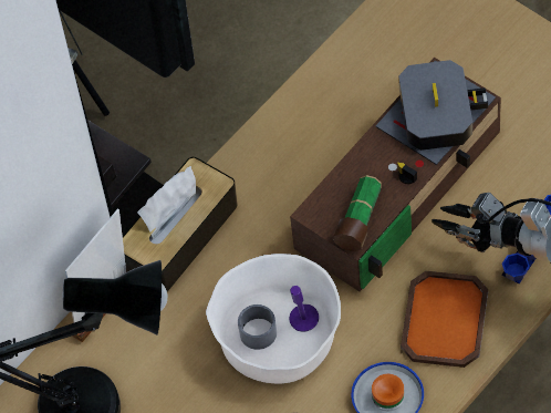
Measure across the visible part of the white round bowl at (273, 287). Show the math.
True size: about 22.8 cm
Opposite edges: (247, 261), (309, 374)
Apparent size = sqrt((309 - 247)^2 + (374 - 261)^2) = 129 px
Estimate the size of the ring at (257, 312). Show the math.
True size: about 7.9 cm
Opposite edges: (257, 304), (257, 349)
Apparent size = 349 - 304 = 45 px
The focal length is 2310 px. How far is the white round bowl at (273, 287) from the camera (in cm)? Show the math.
Depth = focal length * true size / apparent size = 2310 * 22.8 / 129 = 408.3 cm
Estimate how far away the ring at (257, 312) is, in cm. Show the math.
Depth = focal length * true size / apparent size = 2310 * 7.9 / 45 = 405.5 cm
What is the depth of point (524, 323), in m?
4.05
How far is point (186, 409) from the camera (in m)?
4.02
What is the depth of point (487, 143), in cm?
422.0
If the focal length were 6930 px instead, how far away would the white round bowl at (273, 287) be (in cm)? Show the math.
Depth = focal length * true size / apparent size = 6930 * 22.8 / 129 = 1224.8 cm
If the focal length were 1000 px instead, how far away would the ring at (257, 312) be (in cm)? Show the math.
Depth = focal length * true size / apparent size = 1000 * 7.9 / 45 = 175.6 cm
